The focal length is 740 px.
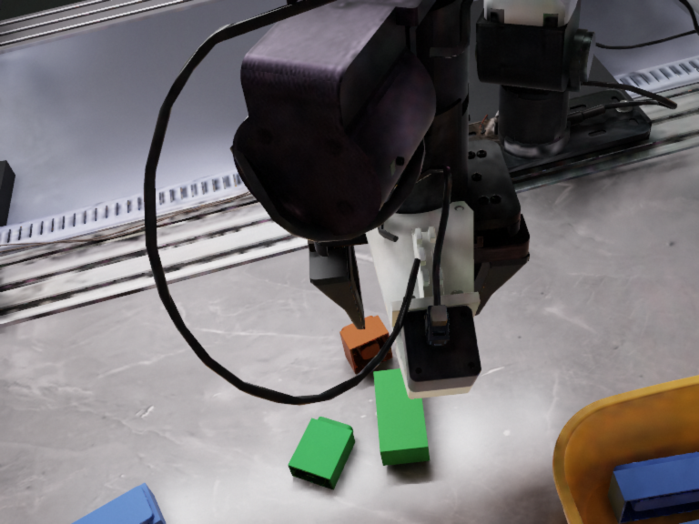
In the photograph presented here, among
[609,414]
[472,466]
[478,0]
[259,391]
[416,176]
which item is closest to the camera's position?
[259,391]

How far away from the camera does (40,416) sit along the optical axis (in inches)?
22.71

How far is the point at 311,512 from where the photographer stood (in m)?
0.492

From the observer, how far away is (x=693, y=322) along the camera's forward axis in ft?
1.814

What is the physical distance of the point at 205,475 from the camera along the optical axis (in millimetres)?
522

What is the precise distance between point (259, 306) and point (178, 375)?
0.087m

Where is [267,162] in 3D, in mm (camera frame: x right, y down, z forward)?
(-30, -36, 269)

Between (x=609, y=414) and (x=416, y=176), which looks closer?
(x=416, y=176)

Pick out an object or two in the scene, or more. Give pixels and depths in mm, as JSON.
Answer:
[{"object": "long green toy brick", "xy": [402, 418], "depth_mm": 504}, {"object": "blue toy brick", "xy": [625, 492], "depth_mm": 437}]

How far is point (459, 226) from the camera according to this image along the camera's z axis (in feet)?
1.156

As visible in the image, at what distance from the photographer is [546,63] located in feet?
1.863

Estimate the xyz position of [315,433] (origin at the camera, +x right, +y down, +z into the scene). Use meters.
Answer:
(-0.024, 0.119, 0.514)

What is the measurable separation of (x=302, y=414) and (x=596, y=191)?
12.93 inches

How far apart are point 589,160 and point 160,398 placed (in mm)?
438

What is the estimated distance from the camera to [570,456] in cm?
45.3

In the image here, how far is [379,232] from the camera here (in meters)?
0.349

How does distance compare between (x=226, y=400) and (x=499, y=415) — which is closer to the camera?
(x=499, y=415)

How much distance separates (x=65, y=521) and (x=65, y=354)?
15.2 centimetres
